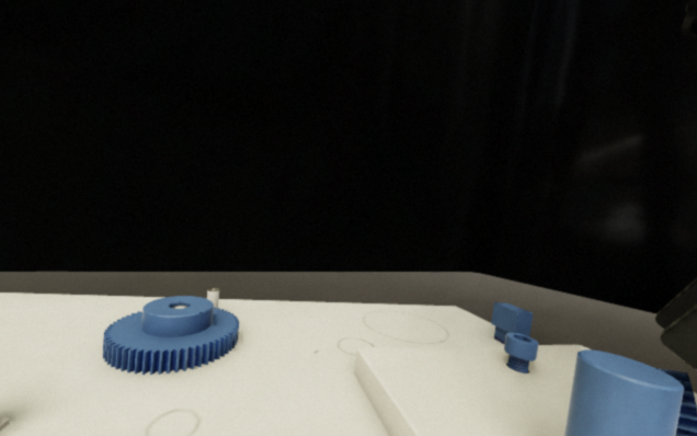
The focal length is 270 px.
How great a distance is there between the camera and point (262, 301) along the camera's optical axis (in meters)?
0.218

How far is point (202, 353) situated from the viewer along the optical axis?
11.6cm

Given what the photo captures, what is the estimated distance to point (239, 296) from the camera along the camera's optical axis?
0.799ft

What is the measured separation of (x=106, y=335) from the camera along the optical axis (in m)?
0.114

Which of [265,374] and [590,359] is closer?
[590,359]

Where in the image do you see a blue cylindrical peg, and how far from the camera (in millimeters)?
(638, 394), 56 millimeters

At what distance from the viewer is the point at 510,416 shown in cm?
9.3

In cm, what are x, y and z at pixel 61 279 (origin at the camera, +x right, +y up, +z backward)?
(-26.5, -5.9, -22.4)

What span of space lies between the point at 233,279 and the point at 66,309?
0.501ft

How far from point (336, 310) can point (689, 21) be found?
0.226 metres

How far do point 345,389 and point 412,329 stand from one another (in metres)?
0.098

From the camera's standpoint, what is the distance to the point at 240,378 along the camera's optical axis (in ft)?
0.369

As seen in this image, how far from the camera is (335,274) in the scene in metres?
0.404

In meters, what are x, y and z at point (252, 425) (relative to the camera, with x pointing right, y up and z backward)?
(-0.034, -0.074, -0.087)

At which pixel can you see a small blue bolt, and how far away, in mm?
[521, 351], 127 mm

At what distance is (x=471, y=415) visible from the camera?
0.298ft

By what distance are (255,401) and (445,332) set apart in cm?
15.1

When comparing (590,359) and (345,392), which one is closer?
(590,359)

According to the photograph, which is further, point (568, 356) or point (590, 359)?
point (568, 356)
